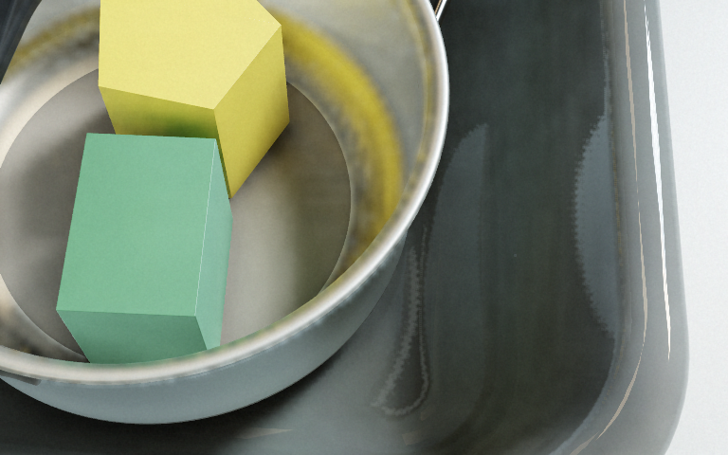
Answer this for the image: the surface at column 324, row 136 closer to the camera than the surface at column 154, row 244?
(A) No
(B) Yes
(A)
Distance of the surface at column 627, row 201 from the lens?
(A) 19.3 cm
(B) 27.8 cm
(A)
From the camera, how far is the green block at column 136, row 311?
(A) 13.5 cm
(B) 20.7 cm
(B)
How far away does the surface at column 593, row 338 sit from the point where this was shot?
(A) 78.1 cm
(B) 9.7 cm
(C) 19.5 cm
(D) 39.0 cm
(C)
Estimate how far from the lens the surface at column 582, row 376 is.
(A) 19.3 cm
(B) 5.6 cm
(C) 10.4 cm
(A)
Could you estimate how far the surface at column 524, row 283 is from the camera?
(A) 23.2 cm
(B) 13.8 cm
(A)
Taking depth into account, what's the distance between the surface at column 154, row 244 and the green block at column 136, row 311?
1.4 cm
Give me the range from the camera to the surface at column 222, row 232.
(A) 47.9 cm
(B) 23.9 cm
(B)
